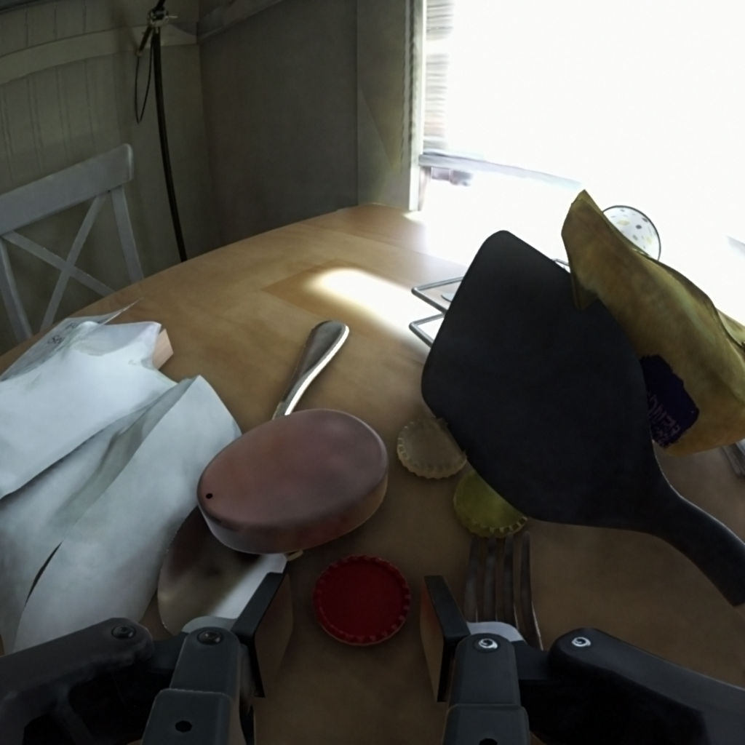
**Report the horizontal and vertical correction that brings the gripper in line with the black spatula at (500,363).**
0.057 meters to the right / 0.080 meters up

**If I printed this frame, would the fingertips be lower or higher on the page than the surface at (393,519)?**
lower

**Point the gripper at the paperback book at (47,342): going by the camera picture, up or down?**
up

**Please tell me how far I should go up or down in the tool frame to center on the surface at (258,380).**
0.078 meters up

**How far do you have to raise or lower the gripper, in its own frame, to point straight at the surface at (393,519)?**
0.018 meters up

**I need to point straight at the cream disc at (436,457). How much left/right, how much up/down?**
0.033 meters to the right / 0.041 meters up

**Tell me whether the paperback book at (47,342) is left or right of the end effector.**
left

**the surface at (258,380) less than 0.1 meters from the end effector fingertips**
no

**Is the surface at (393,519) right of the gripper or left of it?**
right

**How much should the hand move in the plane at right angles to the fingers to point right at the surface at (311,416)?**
0.019 meters to the left / 0.059 meters up

